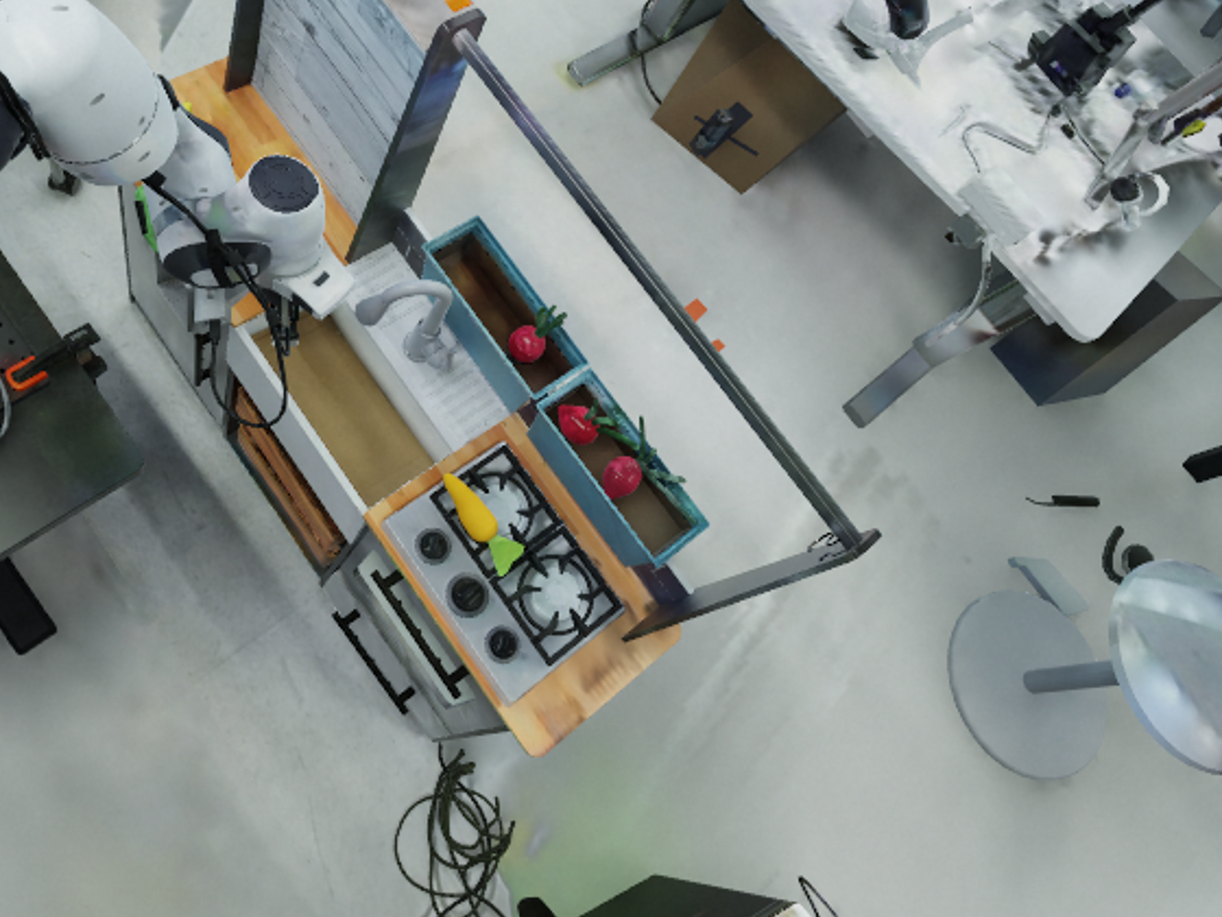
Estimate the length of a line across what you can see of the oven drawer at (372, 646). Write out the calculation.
Real size ≈ 33.1 cm
Edges: (328, 581), (434, 737)
Apparent size = sqrt((434 - 328)^2 + (737 - 581)^2) = 189 px
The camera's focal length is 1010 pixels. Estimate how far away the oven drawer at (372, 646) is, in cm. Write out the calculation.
Depth = focal length * real size / apparent size = 1010 * 33.1 / 189 = 176.9 cm
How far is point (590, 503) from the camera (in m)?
1.38
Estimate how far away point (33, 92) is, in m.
0.72
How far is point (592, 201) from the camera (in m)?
1.05
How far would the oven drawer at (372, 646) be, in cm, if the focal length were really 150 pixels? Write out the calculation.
Depth = focal length * real size / apparent size = 150 * 33.1 / 189 = 26.3 cm
